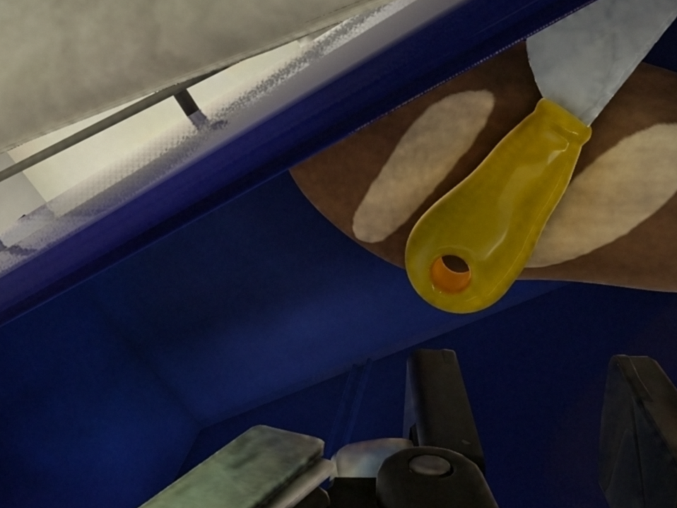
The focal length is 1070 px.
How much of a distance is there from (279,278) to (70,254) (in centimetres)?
15.8

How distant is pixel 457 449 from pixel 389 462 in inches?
0.50

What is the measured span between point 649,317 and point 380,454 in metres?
0.16

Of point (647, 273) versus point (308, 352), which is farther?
point (308, 352)

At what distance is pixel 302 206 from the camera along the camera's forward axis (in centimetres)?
32.5

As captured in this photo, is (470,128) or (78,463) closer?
(470,128)

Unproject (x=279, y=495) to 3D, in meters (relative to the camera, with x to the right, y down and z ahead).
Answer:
(-0.006, 0.026, 0.115)

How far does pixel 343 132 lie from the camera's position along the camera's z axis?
6.60 inches

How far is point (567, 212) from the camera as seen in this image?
24.9 cm

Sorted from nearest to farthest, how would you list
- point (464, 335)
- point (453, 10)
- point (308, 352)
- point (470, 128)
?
point (453, 10)
point (470, 128)
point (464, 335)
point (308, 352)

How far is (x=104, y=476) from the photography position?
0.35 meters

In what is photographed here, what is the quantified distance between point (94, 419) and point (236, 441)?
0.25 m

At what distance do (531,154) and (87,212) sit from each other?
0.10 m

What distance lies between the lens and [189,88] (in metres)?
1.19

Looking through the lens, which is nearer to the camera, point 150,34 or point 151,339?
point 150,34

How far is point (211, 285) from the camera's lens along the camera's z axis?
0.35 meters

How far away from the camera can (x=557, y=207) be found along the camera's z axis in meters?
0.25

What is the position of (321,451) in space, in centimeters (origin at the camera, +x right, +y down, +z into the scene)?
(-0.2, 2.2, 12.0)

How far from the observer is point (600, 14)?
22.5 centimetres

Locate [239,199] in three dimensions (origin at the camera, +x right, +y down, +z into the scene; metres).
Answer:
(-0.031, -0.017, 0.330)

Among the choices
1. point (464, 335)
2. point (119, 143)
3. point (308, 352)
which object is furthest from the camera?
point (119, 143)

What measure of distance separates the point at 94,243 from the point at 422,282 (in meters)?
0.09

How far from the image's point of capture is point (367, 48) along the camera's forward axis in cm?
15.8
